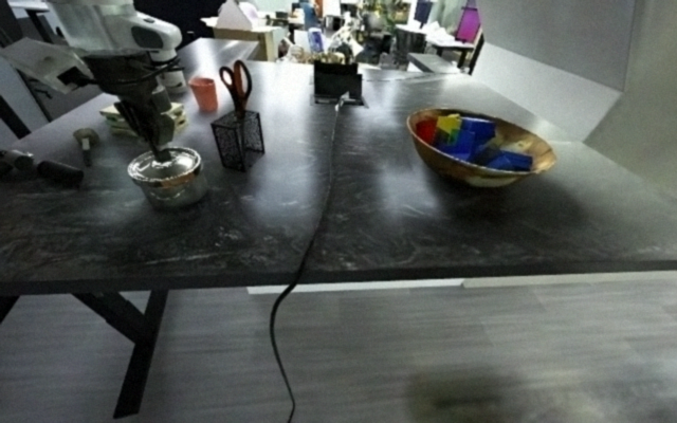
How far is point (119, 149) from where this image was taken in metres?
0.61

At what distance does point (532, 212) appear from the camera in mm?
558

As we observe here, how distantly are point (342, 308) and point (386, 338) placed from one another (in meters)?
0.28

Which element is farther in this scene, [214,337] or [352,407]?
[214,337]

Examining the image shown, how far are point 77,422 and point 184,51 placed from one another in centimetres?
174.6

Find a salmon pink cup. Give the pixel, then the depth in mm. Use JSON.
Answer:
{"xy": [201, 89], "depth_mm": 759}

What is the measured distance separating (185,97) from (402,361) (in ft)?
4.78

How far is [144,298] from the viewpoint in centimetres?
132.7

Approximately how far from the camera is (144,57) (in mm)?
357

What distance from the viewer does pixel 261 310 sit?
132.9cm

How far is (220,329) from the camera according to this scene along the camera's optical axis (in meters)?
1.24

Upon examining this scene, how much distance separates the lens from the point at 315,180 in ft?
1.91

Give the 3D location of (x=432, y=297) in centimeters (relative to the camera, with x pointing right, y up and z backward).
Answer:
(55.4, -51.0, -146.2)

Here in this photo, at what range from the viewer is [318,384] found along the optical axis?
1106 mm

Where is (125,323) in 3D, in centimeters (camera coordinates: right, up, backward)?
(-83.1, -43.5, -96.4)

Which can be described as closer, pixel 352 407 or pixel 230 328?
pixel 352 407

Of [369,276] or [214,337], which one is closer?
[369,276]

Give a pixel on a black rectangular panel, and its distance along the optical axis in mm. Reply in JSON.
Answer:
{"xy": [325, 85], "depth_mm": 1006}

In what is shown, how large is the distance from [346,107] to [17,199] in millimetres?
873
